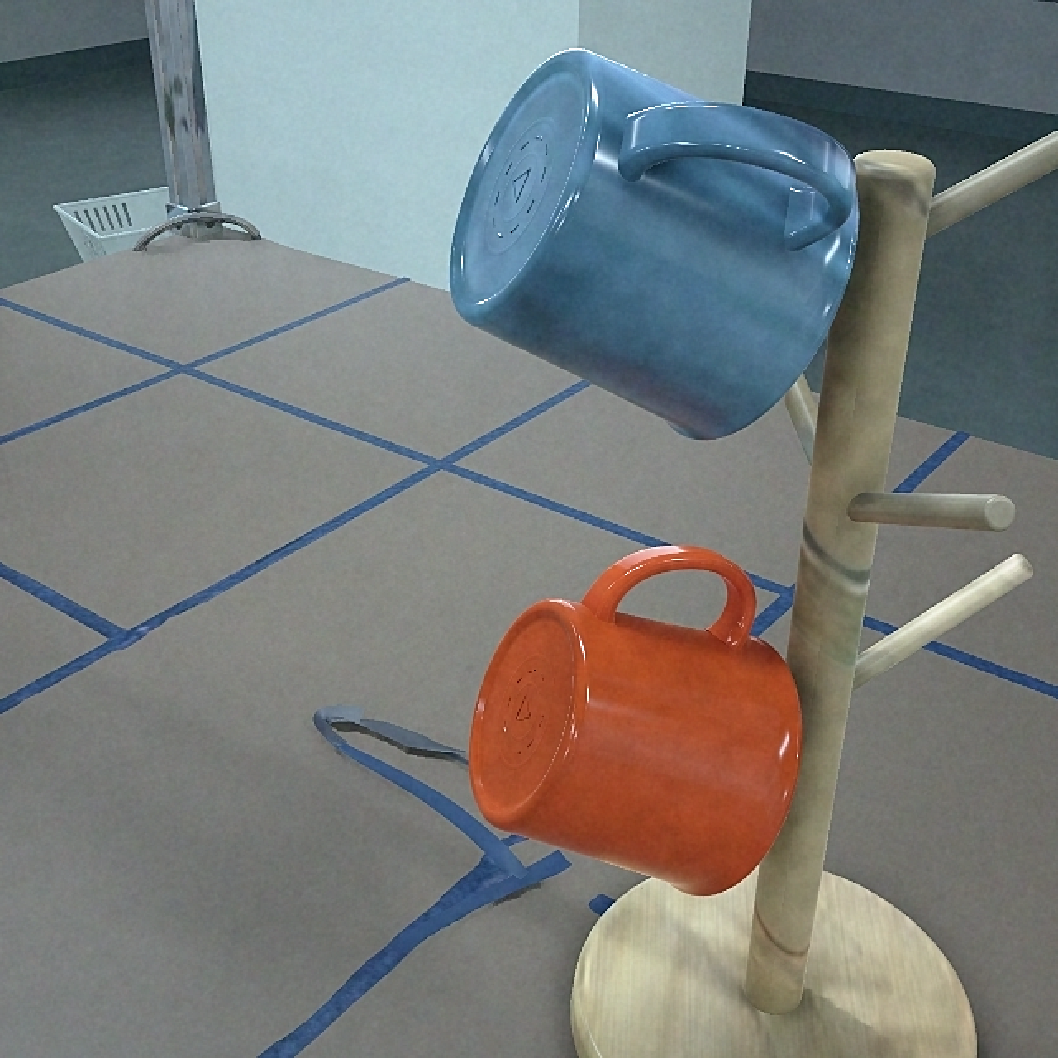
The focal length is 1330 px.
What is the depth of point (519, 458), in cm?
82.1
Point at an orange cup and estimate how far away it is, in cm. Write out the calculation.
Pixel: (710, 781)
Opposite edges: (596, 859), (703, 547)
Size in pixels = √((703 − 596)² + (859 − 547)²) = 330 px
Actual size ≈ 8.9 cm
Distance = focal length × actual size / size in pixels = 1330 × 8.9 / 330 = 35.9 cm
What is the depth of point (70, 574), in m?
0.699
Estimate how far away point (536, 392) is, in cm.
90.8
